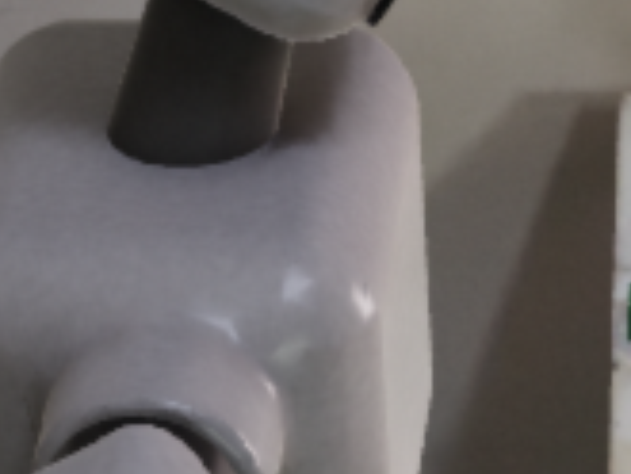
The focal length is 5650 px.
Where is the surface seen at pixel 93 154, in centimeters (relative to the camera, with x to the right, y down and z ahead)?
(-9.6, -3.6, 246.2)

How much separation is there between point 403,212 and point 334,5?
161 mm

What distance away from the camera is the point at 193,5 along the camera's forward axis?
2.419 meters

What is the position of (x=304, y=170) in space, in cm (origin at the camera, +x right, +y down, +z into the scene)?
(-0.5, -2.9, 244.3)

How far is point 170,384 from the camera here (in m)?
2.339

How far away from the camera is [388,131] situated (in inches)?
98.64

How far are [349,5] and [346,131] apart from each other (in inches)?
4.67

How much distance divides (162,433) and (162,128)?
190 mm

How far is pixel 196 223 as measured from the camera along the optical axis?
7.899 feet

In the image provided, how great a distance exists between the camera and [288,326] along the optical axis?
2.380m

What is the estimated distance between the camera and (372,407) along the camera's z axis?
95.30 inches

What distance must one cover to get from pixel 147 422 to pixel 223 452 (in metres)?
0.040

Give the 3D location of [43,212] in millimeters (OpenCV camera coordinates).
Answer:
(-116, -11, 2423)

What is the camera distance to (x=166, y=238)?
2400 mm

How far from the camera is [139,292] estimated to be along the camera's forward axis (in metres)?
2.386

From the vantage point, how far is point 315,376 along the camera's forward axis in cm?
239.0
